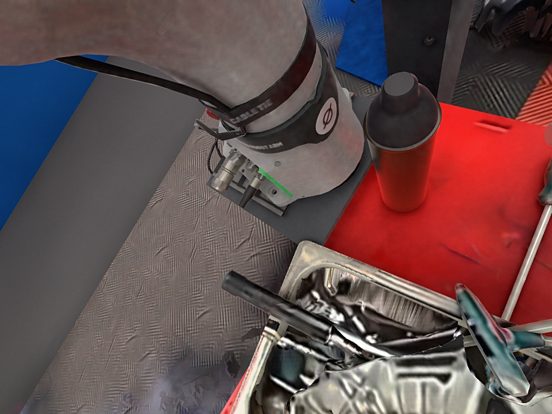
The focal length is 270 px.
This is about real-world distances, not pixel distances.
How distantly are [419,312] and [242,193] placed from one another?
0.954 ft

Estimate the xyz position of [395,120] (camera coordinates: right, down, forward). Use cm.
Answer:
(8.5, -6.2, 18.9)

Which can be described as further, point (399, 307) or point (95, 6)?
point (399, 307)

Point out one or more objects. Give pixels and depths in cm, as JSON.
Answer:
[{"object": "screwdriver", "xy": [515, 293], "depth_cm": 29.2}]

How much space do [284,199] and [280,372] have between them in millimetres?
230

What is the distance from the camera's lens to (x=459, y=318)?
267 mm

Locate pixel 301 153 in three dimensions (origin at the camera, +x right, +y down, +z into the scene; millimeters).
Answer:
(27, -56, 278)

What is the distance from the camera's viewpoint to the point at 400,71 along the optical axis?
2.248 ft

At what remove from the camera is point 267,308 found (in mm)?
326

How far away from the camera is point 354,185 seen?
0.356 meters

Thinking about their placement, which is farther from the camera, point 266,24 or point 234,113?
point 234,113

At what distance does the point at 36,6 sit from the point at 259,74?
12.4 cm

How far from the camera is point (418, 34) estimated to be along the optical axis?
1.843 ft

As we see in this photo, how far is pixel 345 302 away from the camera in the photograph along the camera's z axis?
0.352m

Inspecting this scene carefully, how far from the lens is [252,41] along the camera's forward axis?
160mm

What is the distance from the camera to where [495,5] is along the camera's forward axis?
807 mm

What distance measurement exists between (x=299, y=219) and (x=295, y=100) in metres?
0.193

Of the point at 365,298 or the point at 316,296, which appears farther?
the point at 316,296
